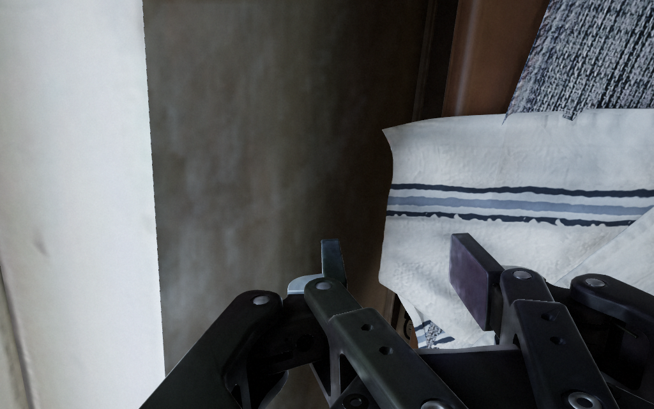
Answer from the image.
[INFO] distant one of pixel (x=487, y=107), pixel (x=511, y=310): pixel (x=487, y=107)
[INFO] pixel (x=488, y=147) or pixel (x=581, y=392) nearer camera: pixel (x=581, y=392)
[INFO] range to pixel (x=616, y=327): 0.121m
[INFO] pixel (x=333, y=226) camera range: 0.343m
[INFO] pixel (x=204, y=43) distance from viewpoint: 0.137m
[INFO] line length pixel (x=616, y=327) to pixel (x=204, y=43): 0.153m
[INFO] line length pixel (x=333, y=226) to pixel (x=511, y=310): 0.240m
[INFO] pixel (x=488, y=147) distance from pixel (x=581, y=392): 0.138m
